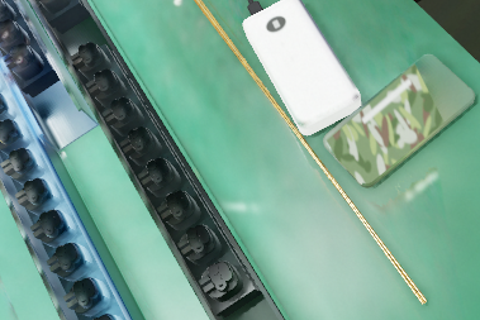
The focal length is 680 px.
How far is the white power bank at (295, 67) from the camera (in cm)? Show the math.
Actual span: about 7.4 cm
Endpoints: (272, 81), (331, 47)
Span in the image = sqrt((331 - 272)^2 + (81 - 47)^2) = 68 px
Distance = focal length * actual span / span in the image = 680 * 7.4 / 68 = 74.0 cm
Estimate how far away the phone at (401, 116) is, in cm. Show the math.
Actual span: about 15.5 cm
Endpoints: (342, 166), (454, 73)
Span in the image = sqrt((454 - 342)^2 + (166 - 73)^2) = 146 px
Distance = focal length * actual span / span in the image = 680 * 15.5 / 146 = 72.2 cm
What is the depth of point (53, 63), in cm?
77.3
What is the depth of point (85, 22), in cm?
84.5
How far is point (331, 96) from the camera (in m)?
0.711
